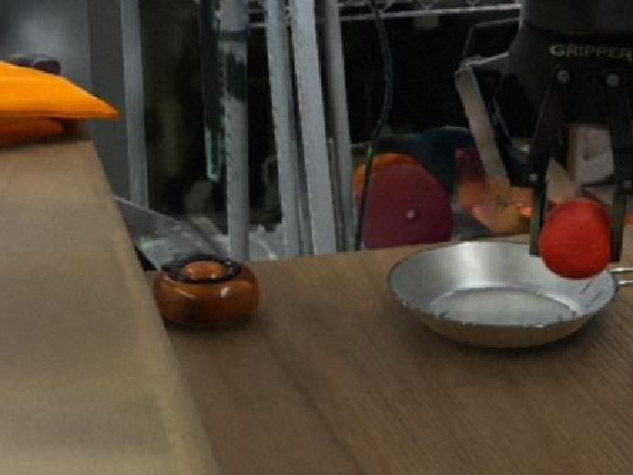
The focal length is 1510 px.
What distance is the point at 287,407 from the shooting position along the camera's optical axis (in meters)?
0.794

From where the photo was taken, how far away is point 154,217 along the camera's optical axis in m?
2.313

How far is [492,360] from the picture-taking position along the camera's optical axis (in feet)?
2.773

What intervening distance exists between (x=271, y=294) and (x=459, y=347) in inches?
5.41

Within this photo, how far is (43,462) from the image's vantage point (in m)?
0.471

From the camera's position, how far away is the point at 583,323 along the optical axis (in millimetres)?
863

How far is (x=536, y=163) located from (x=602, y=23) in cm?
8.8

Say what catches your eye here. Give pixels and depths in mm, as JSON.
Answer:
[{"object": "red rounded toy", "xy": [570, 256], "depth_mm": 785}, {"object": "silver pan", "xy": [471, 301], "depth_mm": 923}]

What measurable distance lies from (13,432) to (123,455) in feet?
0.135

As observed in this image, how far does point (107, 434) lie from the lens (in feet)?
1.599

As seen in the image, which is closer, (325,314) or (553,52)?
(553,52)

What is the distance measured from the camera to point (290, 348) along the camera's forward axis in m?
0.863

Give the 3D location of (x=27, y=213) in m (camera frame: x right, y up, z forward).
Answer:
(-0.130, 0.011, 0.690)

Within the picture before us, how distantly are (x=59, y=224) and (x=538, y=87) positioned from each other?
257 mm

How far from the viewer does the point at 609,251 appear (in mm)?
792

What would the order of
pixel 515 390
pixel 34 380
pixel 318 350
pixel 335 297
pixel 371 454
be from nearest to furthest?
pixel 34 380
pixel 371 454
pixel 515 390
pixel 318 350
pixel 335 297

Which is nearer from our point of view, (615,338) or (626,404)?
(626,404)

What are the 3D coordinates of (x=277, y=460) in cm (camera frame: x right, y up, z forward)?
(-1.9, -10.9, 74.0)
